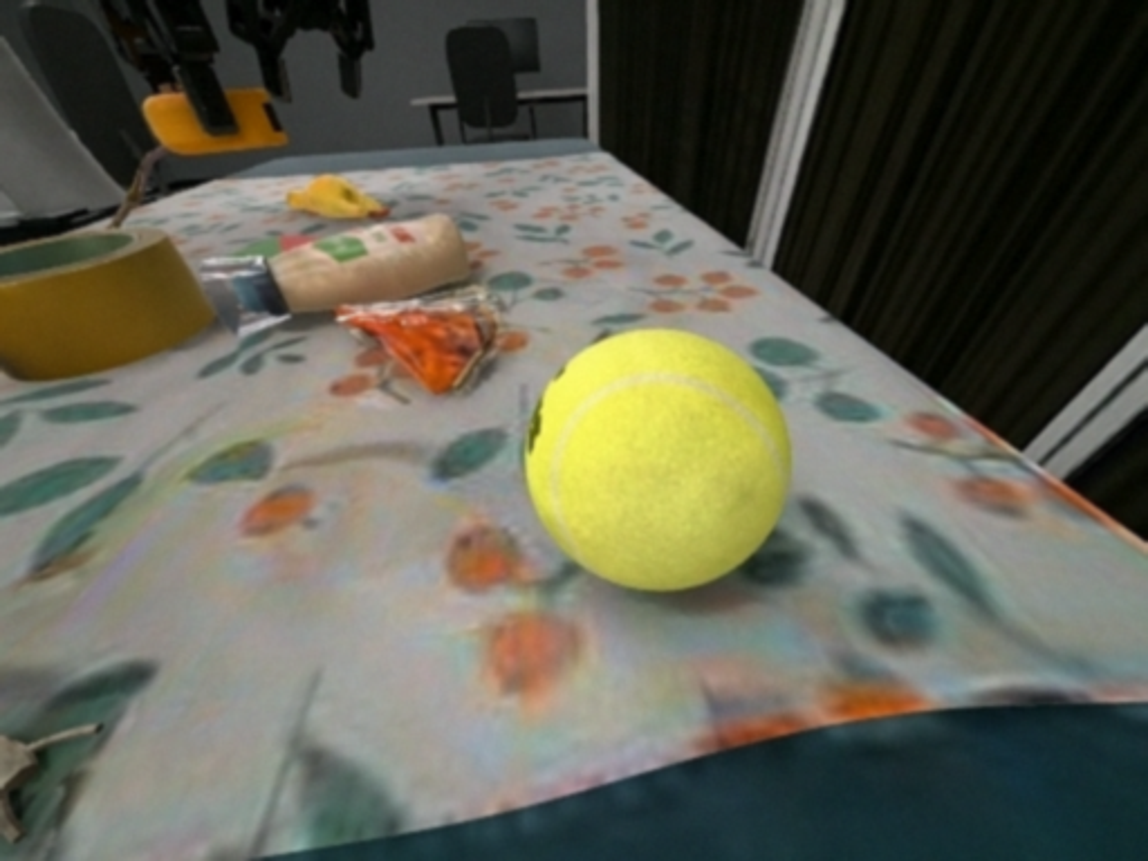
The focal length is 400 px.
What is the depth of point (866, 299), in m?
0.608
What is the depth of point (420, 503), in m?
0.143
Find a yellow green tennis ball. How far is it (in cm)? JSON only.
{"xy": [682, 478], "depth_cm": 7.5}
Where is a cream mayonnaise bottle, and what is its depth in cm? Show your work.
Position in the image: (348, 279)
Endpoints: (327, 237), (341, 304)
Span in pixels = sqrt((341 - 327)^2 + (304 - 237)^2) = 68 px
Actual span: about 4.4 cm
Depth = focal length * actual span / span in pixels = 400 * 4.4 / 68 = 25.9 cm
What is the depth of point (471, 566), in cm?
12.4
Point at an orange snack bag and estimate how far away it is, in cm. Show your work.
Position in the image: (442, 364)
Endpoints: (374, 354), (508, 334)
Span in pixels = sqrt((508 - 374)^2 + (354 - 334)^2) = 135 px
Actual span: about 6.4 cm
Depth = focal length * actual span / span in pixels = 400 * 6.4 / 135 = 19.0 cm
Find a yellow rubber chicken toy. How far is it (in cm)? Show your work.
Position in the image: (339, 196)
Endpoints: (307, 189), (390, 212)
Span in pixels = sqrt((390 - 307)^2 + (212 - 189)^2) = 86 px
Actual span: about 9.3 cm
Depth = focal length * actual span / span in pixels = 400 * 9.3 / 86 = 43.3 cm
